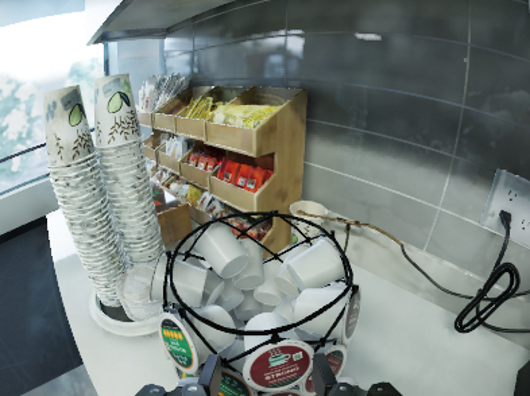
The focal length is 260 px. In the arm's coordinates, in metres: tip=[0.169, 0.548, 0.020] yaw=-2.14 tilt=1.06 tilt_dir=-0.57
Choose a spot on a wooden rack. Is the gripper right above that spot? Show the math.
Wooden rack: at (279, 154)
Where the gripper would land: (266, 375)
Offset right in the image: about 0.028 m
Offset up in the image: about 0.425 m
Image right, in the arm's axes = (cos(yaw), sin(yaw)) = (cos(-2.14), sin(-2.14)) = (-0.539, -0.842)
Image up, in the arm's axes = (-sin(yaw), cos(yaw)) = (0.842, -0.539)
Move = offset right * image right + offset up * image up = 0.028 * (-0.539, -0.842) + 0.425 * (0.842, -0.539) = (0.343, -0.253) m
New position = tip + move = (0.169, 0.548) + (0.343, -0.253) = (0.512, 0.295) m
Distance to move = sqrt(0.343^2 + (-0.253)^2) = 0.426 m
Lined up (within 0.02 m)? 0.426 >= 0.02, so no
